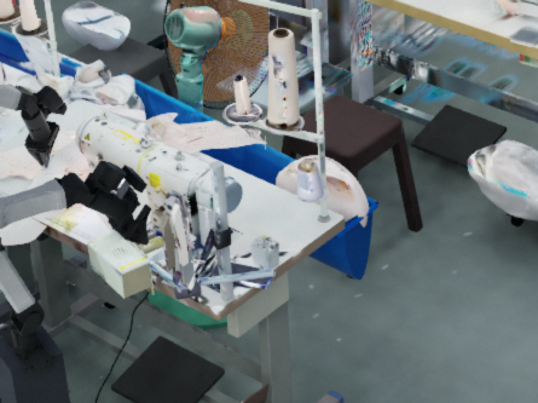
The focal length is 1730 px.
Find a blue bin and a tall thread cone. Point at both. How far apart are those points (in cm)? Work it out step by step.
Blue bin: pixel (348, 255), depth ≈ 493.0 cm
Tall thread cone: pixel (282, 62), depth ≈ 456.7 cm
Offset across the image ≈ 54.6 cm
Depth offset = 493.0 − 456.7 = 36.3 cm
Distance = √(offset across the image² + depth offset²) = √(54.6² + 36.3²) = 65.6 cm
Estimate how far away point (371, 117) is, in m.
5.867
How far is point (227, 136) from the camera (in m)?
5.181
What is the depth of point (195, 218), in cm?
465.9
